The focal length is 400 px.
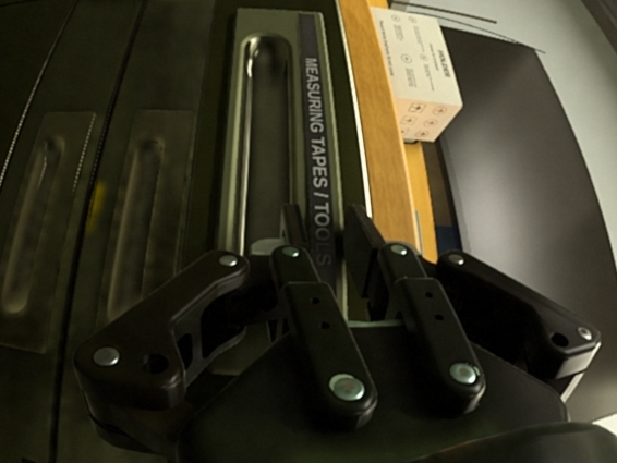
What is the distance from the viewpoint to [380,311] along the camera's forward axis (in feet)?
0.430

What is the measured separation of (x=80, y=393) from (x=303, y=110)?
0.743 ft

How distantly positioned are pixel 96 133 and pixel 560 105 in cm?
163.8

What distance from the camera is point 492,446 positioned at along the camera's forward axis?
3.7 centimetres

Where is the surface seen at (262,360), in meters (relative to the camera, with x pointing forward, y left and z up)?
(0.083, 0.009, -0.027)

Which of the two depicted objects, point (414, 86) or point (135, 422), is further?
point (414, 86)

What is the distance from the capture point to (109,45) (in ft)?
1.093

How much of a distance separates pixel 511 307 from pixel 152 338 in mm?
95

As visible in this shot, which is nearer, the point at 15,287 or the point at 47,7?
the point at 15,287

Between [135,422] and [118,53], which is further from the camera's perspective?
[118,53]

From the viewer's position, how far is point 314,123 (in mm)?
188

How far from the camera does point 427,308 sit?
0.303 feet

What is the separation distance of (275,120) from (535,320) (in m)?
0.159

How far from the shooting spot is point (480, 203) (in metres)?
1.100

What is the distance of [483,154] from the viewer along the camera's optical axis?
1.171 m

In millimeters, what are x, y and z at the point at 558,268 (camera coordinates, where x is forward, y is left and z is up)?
(1066, -760, -126)

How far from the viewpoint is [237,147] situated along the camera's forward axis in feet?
0.590
